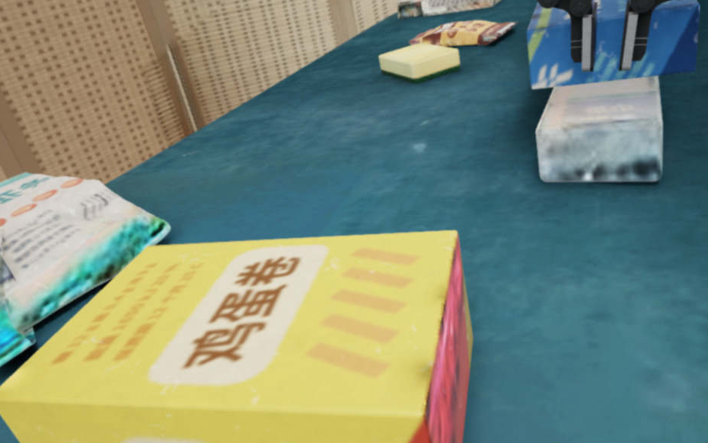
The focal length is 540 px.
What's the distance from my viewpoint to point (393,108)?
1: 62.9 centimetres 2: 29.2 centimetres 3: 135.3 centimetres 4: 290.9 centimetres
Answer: 1
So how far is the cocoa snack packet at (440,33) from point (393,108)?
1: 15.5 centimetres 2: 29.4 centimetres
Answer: 2
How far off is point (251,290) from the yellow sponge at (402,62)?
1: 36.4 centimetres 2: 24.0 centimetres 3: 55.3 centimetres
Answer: 3
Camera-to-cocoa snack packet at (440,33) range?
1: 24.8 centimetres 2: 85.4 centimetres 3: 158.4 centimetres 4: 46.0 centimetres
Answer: 2
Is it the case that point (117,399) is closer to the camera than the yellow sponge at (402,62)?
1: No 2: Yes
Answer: 2
